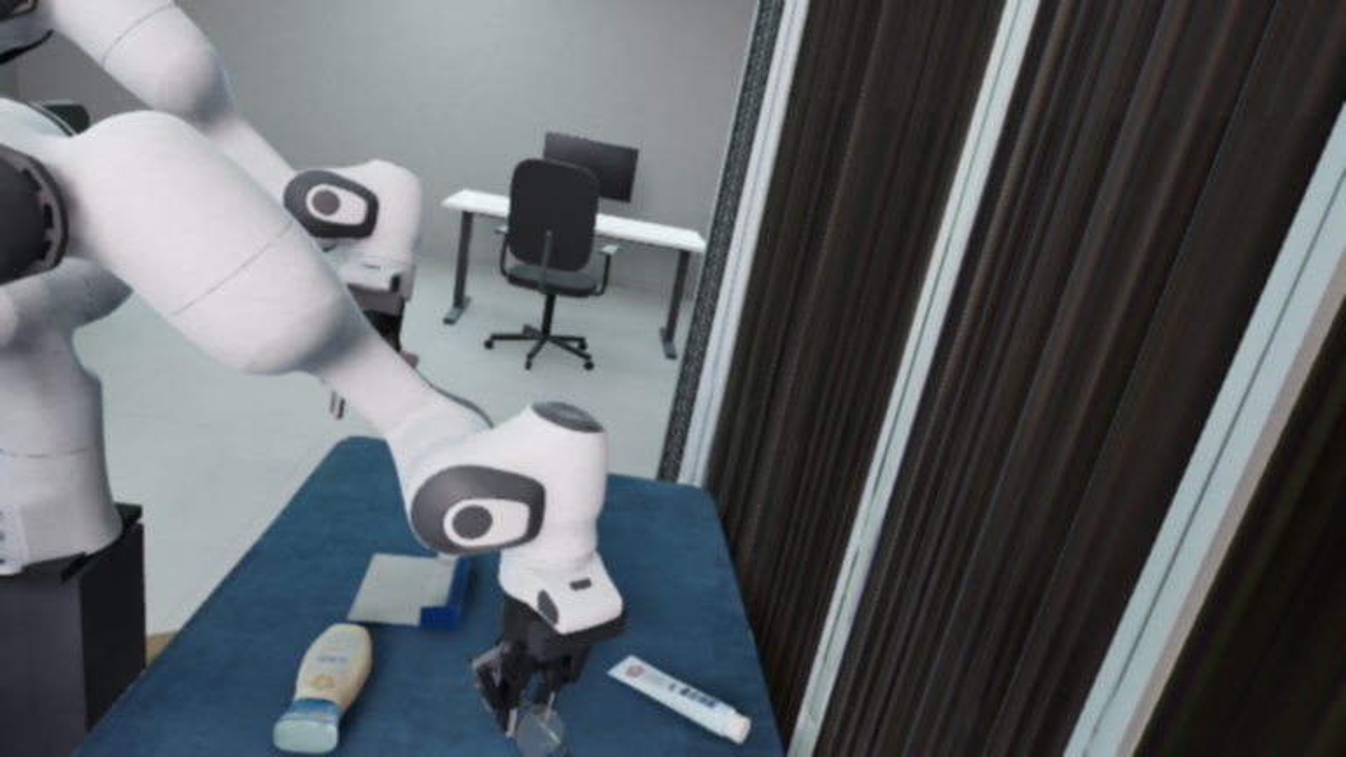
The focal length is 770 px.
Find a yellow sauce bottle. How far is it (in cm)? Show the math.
Location: (340, 659)
Opposite edges: (305, 655), (366, 679)
Apparent size = √((366 - 305)² + (679 - 655)²) = 66 px
Real size ≈ 7.1 cm
Depth = focal length × real size / apparent size = 770 × 7.1 / 66 = 82.8 cm
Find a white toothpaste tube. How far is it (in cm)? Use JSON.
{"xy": [686, 694], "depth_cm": 93.8}
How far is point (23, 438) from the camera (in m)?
0.916
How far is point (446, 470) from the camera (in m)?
0.632
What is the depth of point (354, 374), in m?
0.672
